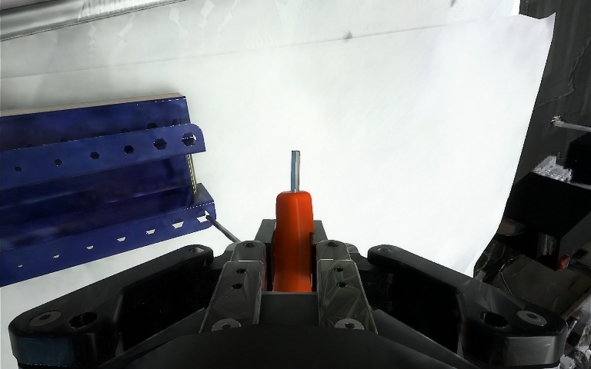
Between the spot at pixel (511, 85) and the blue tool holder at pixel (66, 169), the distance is 0.641 m.
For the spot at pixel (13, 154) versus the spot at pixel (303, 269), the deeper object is the spot at pixel (13, 154).
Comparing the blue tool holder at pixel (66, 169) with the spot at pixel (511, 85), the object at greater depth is the spot at pixel (511, 85).
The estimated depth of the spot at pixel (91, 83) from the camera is 0.277 m.
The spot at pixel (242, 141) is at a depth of 0.360 m.
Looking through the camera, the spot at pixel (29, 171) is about 0.210 m away.
